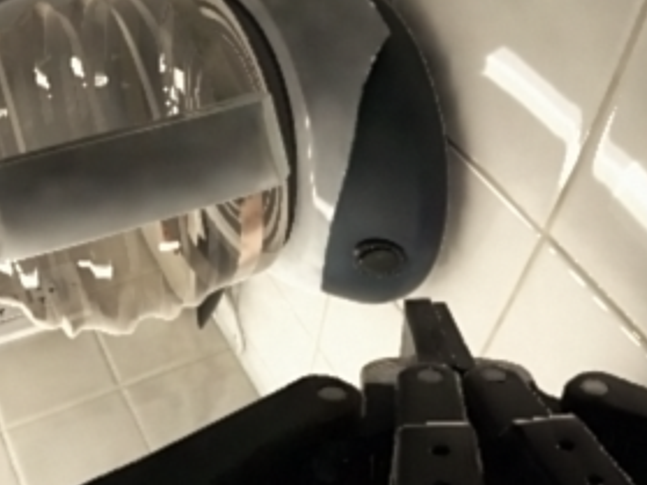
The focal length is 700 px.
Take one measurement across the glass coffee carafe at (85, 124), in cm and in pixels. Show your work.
Real size ≈ 13.4 cm
Endpoints: (44, 0), (149, 315)
Size in the image = √((149 - 44)² + (315 - 0)²) = 332 px
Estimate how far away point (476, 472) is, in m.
0.09
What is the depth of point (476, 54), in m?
0.25
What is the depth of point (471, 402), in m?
0.12
